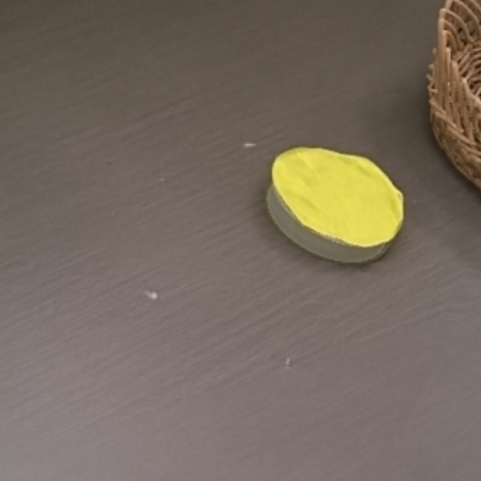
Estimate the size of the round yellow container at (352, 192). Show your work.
Actual span ≈ 8.9 cm
Edges: (267, 183), (400, 227)
Apparent span = √((400 - 267)² + (227 - 183)²) = 140 px
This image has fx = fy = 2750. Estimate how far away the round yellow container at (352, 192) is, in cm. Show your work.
Distance from the camera = focal length × actual span / apparent span = 2750 × 8.9 / 140 = 174.8 cm
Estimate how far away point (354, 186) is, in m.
1.769
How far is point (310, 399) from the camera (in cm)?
163.1
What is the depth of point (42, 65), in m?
1.773
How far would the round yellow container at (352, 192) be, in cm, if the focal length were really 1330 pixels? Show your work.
Distance from the camera = focal length × actual span / apparent span = 1330 × 8.9 / 140 = 84.5 cm
